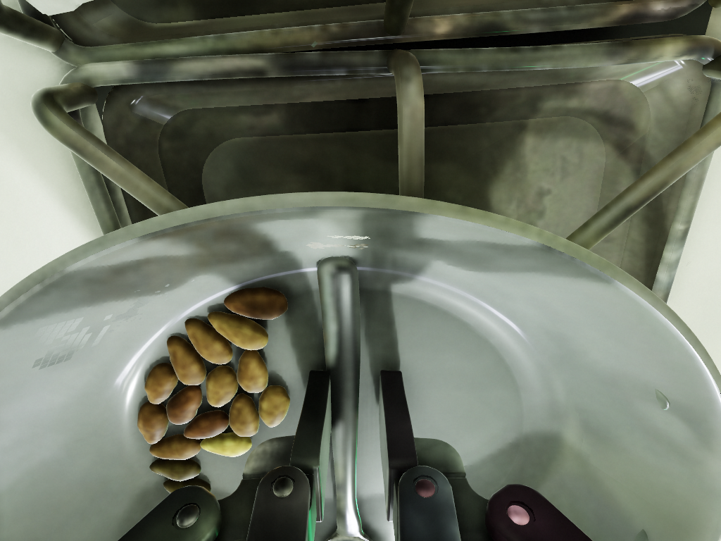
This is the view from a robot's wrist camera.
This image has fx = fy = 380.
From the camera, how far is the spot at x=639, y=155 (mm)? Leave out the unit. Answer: 148
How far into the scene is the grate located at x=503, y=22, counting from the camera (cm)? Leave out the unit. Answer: 11.9
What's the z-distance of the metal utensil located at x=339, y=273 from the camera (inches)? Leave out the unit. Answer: 4.1
